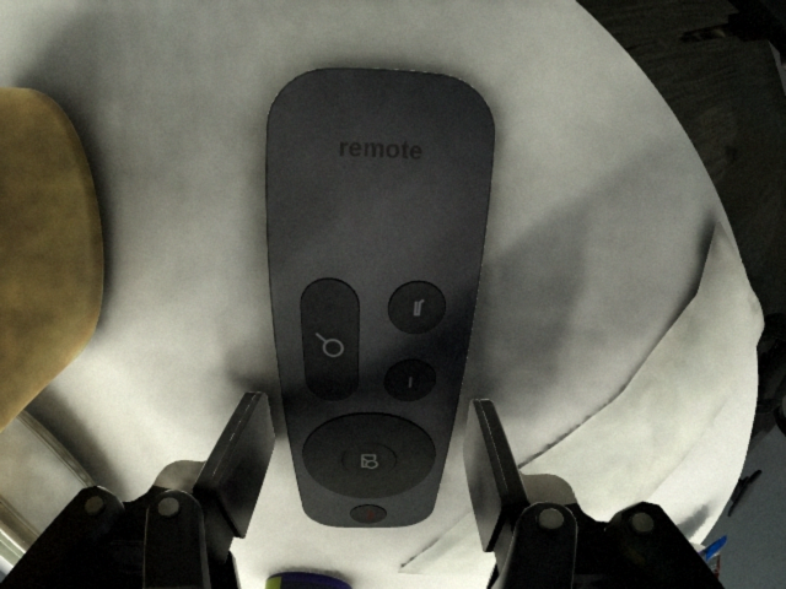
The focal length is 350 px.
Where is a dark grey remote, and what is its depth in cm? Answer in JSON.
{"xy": [350, 247], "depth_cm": 7.0}
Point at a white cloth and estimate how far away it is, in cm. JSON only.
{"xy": [680, 410], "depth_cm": 11.3}
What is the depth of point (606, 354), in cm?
9.7
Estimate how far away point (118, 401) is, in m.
0.092
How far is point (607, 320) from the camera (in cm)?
9.2
